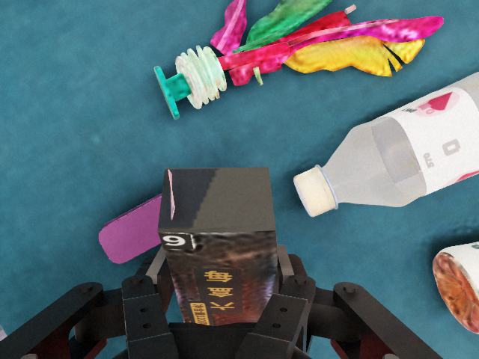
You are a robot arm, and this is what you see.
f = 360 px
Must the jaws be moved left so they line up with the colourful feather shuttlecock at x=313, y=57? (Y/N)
N
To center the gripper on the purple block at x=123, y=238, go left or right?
left
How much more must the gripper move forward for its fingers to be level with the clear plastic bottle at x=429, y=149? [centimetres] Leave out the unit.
5.1
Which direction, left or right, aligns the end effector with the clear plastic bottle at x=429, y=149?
right
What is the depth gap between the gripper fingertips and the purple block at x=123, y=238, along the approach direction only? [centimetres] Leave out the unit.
6.7
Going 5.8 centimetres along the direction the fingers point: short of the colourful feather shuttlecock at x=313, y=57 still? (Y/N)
Y
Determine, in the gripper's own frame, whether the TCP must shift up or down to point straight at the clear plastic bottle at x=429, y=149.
up
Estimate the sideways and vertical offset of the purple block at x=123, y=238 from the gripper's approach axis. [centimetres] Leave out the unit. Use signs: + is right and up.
(-7.4, -1.1)
